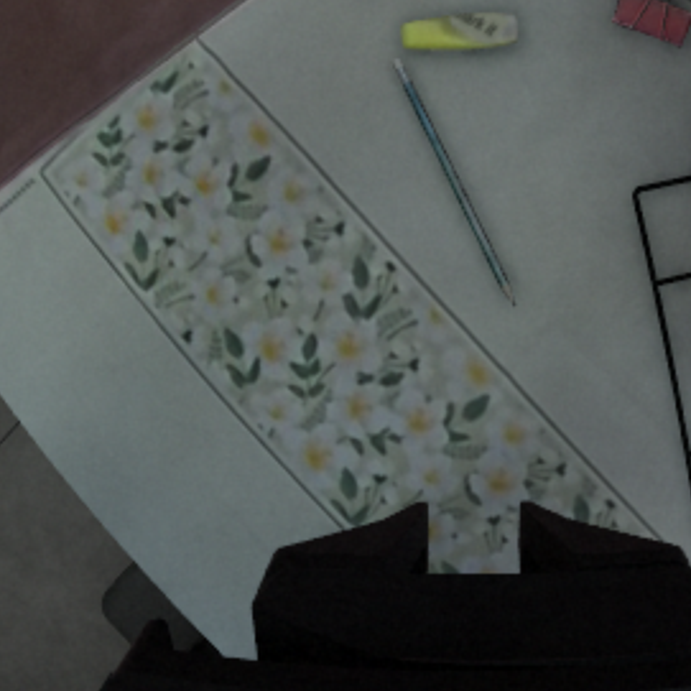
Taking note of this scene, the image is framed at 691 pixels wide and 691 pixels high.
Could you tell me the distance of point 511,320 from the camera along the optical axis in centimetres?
49.8

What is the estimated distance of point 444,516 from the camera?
51.5 centimetres

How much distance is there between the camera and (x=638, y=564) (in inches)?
4.28

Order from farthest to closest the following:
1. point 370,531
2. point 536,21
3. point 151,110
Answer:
point 151,110
point 536,21
point 370,531

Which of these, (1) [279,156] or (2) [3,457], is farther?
(2) [3,457]

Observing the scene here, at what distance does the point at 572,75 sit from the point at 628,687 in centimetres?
47.3

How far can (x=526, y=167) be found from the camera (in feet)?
1.602

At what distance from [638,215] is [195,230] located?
31.1cm

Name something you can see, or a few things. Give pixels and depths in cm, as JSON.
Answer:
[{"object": "pink binder clip", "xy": [659, 24], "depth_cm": 45.5}]

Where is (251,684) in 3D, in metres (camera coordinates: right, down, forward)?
(-0.013, 0.044, 0.091)

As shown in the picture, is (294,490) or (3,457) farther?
(3,457)

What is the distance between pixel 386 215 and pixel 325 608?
0.418 m

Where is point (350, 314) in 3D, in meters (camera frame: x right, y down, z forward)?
(0.004, -0.021, 0.514)

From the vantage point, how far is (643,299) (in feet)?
1.578

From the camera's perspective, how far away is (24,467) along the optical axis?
1.405m

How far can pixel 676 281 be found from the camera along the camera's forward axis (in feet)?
1.553

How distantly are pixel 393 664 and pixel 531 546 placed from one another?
6.8 centimetres

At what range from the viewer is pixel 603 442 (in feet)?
1.616
